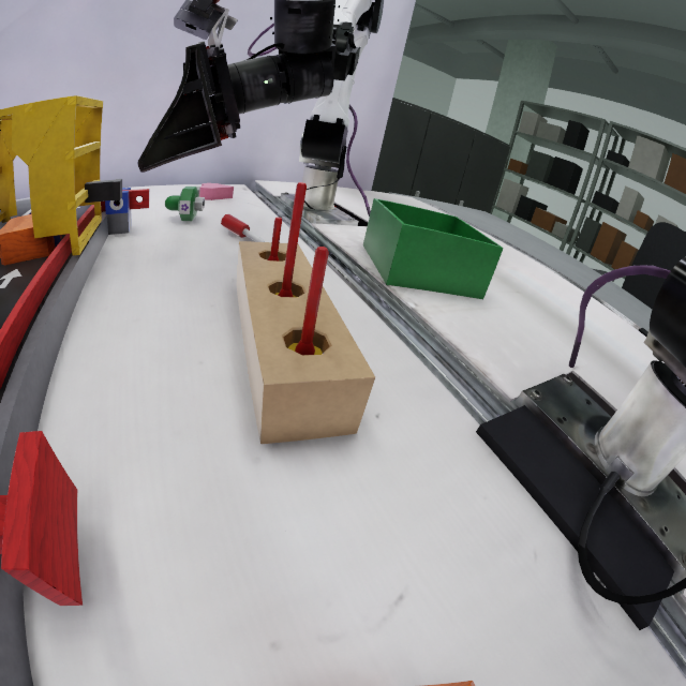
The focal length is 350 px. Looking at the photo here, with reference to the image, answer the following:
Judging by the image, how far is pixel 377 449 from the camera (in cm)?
19.0

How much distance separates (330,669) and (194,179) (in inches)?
35.56

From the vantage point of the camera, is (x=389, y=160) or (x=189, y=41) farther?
(x=389, y=160)

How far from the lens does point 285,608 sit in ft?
0.355

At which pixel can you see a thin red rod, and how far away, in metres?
[319,256], 0.157 metres

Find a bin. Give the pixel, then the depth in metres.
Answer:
(402,234), 0.338 metres

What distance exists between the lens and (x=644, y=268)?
6.64 inches

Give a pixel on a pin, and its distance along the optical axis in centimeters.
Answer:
[240,232], 42.1 centimeters

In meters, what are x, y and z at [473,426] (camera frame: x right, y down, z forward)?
(0.089, 0.057, 0.220)

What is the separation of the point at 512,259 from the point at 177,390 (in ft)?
2.167

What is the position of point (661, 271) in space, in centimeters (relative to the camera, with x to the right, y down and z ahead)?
(21.6, -4.8, 16.0)

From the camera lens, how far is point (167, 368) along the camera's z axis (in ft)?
0.681

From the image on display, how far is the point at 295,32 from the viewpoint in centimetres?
21.9

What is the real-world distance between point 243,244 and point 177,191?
0.481 m

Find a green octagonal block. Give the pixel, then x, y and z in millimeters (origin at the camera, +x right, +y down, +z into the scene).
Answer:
[188, 194], at (-222, -212, 430)

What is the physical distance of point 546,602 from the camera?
4.59 inches

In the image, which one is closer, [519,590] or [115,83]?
[519,590]

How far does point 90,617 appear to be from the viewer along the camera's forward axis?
0.078 m

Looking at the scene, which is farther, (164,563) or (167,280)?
(167,280)

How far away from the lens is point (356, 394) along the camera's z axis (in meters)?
0.175

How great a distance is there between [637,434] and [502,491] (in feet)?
0.332
